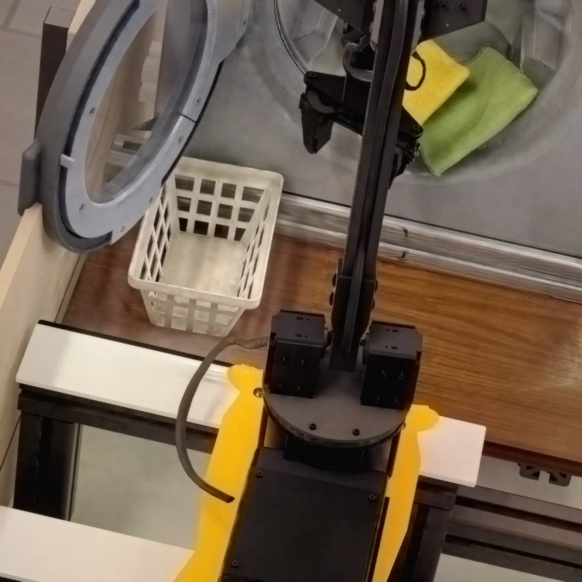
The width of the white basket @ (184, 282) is 0.3 feet.
